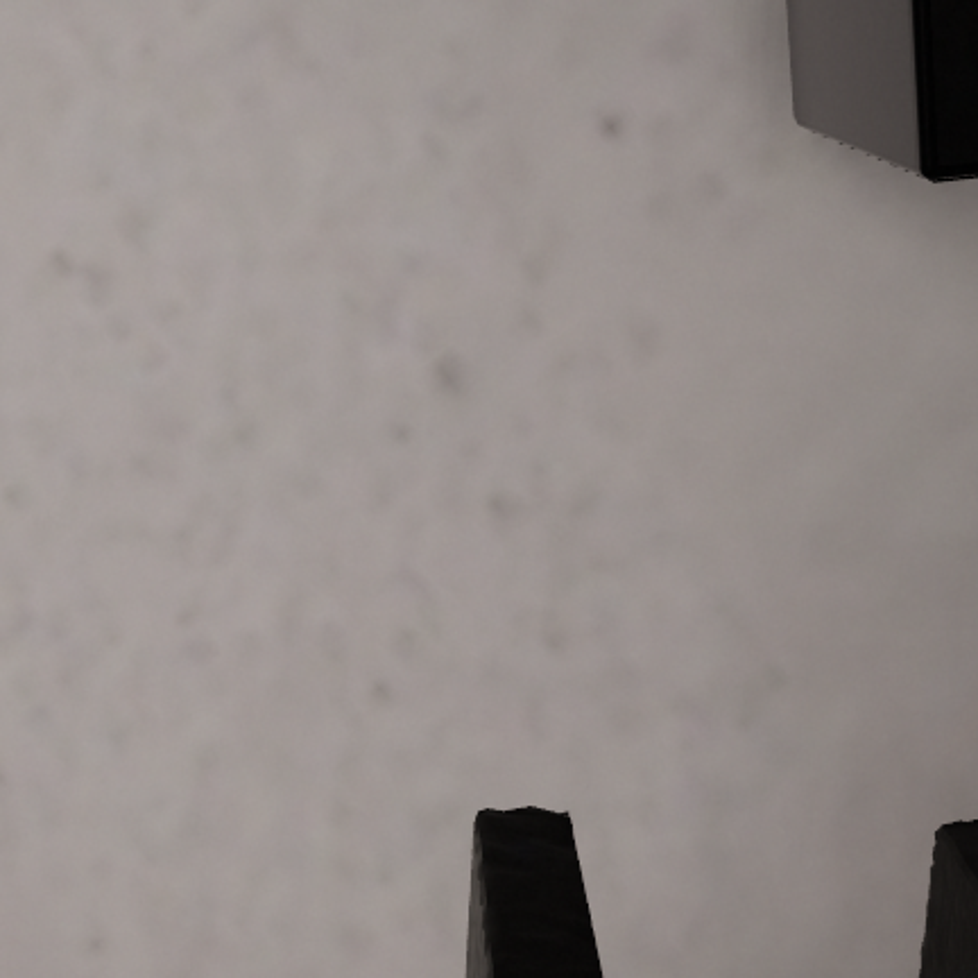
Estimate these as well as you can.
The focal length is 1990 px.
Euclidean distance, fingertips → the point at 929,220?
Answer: Measured at the fingertips, my distance to the point at 929,220 is 11.8cm.
